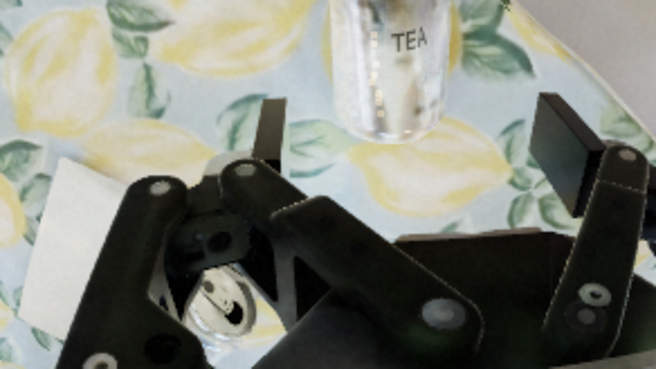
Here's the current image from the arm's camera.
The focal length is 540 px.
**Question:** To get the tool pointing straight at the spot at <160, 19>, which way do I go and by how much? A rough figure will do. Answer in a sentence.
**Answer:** You point straight at the spot at <160, 19> after moving 11 centimetres left and 0 centimetres up.

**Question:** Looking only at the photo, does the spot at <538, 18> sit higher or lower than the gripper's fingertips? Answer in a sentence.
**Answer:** In the photo, the spot at <538, 18> appears higher than the gripper's fingertips.

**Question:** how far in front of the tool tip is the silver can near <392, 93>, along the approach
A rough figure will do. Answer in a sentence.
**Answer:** Ignoring sideways offset, the silver can near <392, 93> is ahead of the fingertips along the approach axis by 5 centimetres.

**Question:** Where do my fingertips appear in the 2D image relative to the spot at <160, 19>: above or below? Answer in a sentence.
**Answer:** The fingertips appear below the spot at <160, 19> in the 2D image.

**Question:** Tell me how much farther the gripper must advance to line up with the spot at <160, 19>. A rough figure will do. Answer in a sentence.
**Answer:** Counting only the direction the gripper points, the spot at <160, 19> is ahead of the jaw tips by 10 centimetres.

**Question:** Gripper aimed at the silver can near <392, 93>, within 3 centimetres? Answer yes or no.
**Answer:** Yes

